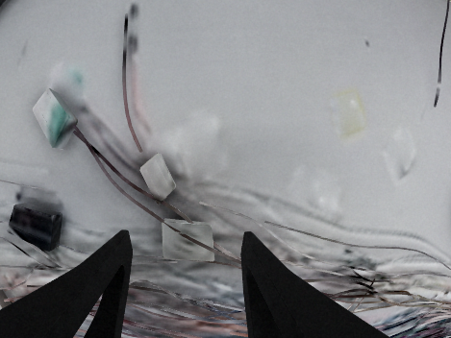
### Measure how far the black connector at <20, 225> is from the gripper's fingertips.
10.3cm

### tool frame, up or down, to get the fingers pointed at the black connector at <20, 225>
Down

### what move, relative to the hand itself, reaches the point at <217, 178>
1.6cm to the right, then 0.5cm up, then 4.4cm forward

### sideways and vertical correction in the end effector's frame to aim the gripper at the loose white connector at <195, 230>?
0.4cm to the right, then 1.4cm down

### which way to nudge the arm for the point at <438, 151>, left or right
Right

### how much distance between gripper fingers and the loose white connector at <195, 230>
2.6cm

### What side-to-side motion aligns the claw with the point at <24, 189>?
10.6cm to the left

